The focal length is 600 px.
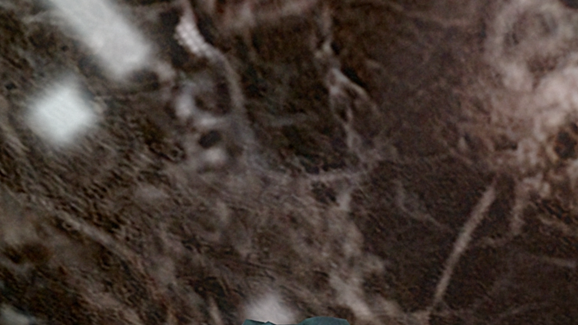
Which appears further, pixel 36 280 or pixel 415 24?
pixel 36 280

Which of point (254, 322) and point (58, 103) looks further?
point (58, 103)

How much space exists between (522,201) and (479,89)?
37mm

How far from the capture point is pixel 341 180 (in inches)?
6.43

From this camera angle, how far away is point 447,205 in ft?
0.55

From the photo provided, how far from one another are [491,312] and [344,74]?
91 mm

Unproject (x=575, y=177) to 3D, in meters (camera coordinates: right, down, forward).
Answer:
(0.078, 0.004, 0.163)

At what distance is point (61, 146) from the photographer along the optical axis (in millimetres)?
158

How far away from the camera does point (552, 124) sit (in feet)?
0.51

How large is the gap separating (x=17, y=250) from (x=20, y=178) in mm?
25

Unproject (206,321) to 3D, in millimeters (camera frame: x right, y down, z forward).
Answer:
(-26, 50, 186)

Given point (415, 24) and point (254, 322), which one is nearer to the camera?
point (254, 322)

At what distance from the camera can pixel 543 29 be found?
0.14 m

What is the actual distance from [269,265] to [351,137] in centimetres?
4.7

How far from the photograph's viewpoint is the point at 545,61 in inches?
5.82

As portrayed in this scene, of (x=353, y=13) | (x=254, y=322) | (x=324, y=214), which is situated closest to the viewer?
(x=254, y=322)

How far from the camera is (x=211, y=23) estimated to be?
0.470 ft

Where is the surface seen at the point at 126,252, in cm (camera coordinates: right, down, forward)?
(-4.8, 2.6, 17.4)

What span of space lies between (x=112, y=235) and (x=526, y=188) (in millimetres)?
117

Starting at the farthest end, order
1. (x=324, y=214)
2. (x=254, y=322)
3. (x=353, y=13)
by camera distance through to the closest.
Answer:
(x=324, y=214) → (x=353, y=13) → (x=254, y=322)

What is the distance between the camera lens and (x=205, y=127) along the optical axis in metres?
0.16

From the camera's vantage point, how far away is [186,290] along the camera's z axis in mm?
181

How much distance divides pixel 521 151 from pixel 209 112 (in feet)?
0.28
